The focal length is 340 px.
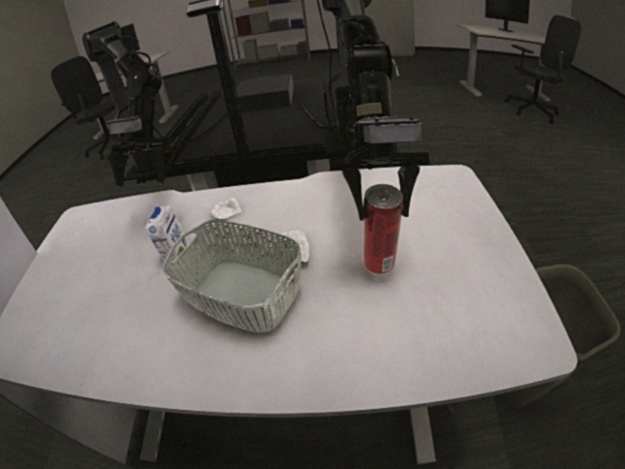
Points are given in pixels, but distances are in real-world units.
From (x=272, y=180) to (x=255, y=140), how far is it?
0.169 metres

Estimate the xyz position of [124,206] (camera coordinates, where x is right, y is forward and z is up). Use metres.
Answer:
(-0.522, 0.846, 0.080)

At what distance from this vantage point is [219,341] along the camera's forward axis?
1.675 ft

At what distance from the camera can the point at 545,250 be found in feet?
5.062

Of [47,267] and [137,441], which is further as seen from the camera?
[137,441]

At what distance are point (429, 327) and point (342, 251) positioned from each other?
22.1 cm

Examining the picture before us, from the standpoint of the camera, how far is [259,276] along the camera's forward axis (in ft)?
1.989

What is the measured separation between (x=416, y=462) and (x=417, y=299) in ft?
2.513

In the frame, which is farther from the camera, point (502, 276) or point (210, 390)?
point (502, 276)

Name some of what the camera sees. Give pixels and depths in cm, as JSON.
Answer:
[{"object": "green basket", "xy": [228, 295], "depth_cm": 57.7}, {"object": "red soda can", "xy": [382, 252], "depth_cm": 50.9}]

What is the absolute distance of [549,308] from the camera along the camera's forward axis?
1.581 ft

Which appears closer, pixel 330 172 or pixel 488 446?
pixel 330 172

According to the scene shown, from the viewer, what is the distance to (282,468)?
94.5 centimetres

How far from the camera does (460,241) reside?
62.6cm

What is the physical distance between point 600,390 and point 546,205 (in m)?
1.235

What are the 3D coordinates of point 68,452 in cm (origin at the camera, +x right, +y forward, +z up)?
(-100.5, 94.3, -89.6)

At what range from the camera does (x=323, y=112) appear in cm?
118.8

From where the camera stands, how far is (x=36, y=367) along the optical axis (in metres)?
0.470
